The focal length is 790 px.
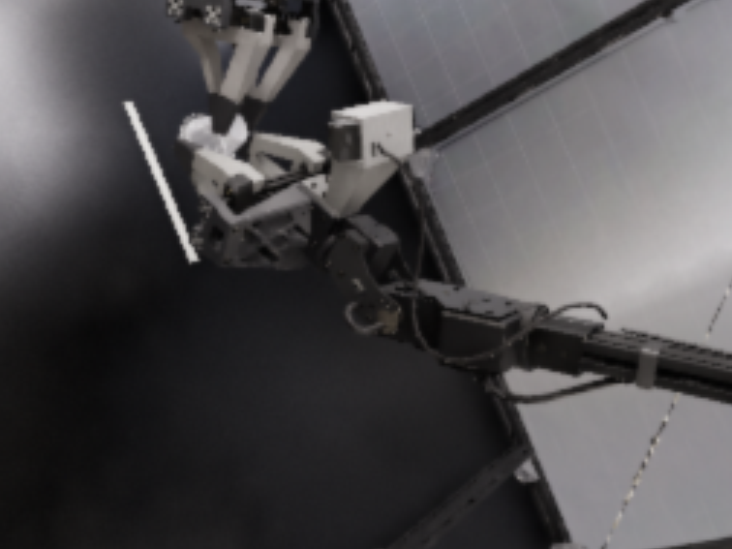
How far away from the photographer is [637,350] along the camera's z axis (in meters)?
0.475

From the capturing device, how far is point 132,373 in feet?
1.929

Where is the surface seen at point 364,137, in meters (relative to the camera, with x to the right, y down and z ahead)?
(-0.001, -0.087, 0.518)

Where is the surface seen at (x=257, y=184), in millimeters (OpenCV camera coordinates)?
(-79, -64, 580)

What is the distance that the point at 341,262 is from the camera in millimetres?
566

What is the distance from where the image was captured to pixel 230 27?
22.47 inches

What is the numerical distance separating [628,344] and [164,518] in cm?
34.2

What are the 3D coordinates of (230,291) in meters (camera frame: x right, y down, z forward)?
(-0.120, 0.017, 0.703)

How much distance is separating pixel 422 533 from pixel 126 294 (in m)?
0.362

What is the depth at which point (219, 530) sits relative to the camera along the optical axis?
594 mm

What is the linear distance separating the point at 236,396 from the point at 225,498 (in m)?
0.088

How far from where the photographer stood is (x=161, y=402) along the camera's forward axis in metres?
0.598

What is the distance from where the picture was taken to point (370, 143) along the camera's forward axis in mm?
524

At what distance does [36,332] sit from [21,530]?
0.435ft

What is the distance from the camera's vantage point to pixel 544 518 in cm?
97.5

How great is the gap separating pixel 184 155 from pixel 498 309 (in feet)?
0.908

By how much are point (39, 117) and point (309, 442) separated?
349 mm

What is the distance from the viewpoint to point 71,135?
0.631m

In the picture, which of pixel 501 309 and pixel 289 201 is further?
pixel 289 201
